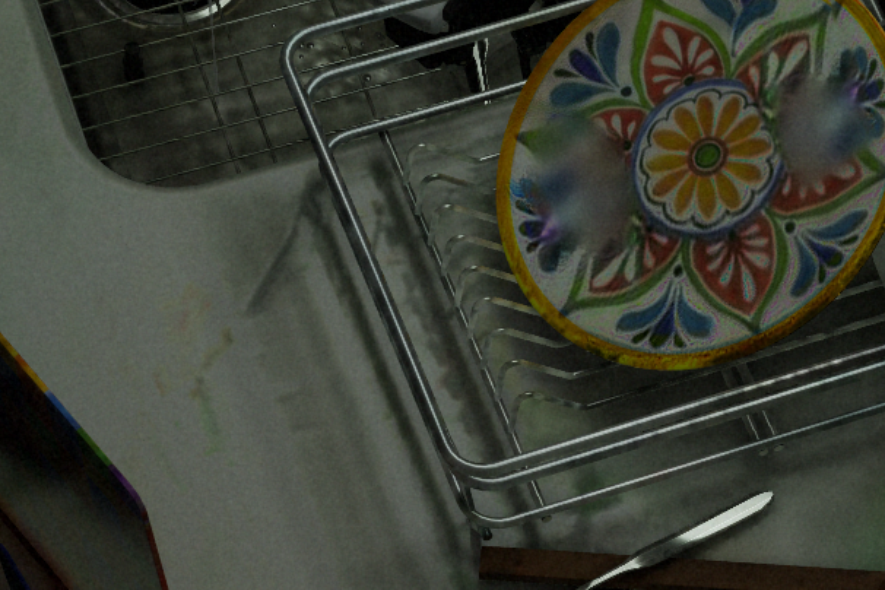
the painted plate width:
1 ft
